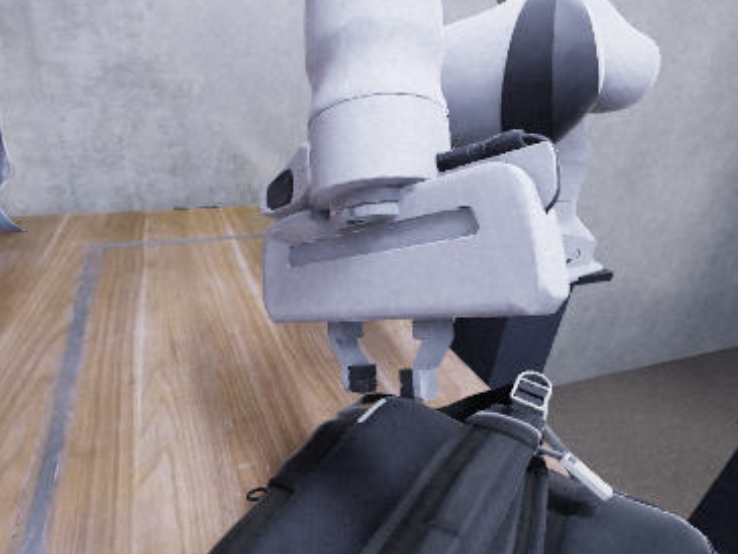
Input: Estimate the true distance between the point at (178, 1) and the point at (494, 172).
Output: ~97.2 cm
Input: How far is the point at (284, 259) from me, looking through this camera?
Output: ~31.0 cm
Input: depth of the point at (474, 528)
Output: ~26.9 cm
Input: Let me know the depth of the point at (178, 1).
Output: ~89.5 cm
